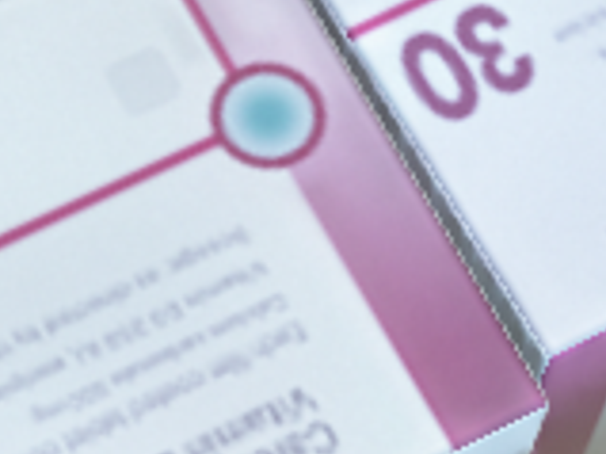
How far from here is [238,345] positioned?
1.043ft

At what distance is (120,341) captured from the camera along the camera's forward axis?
31.7 centimetres

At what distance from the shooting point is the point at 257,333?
1.044ft

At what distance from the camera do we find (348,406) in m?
0.317

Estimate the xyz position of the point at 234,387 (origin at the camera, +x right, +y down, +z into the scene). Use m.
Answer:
(-0.005, 0.012, 0.316)

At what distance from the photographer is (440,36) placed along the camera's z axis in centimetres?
32.9

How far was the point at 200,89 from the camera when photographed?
0.326 m

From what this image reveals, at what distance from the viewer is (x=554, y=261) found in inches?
12.70

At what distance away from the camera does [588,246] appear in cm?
32.3

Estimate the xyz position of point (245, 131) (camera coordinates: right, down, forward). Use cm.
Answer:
(-0.4, -0.7, 32.5)

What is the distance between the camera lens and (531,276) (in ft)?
1.057
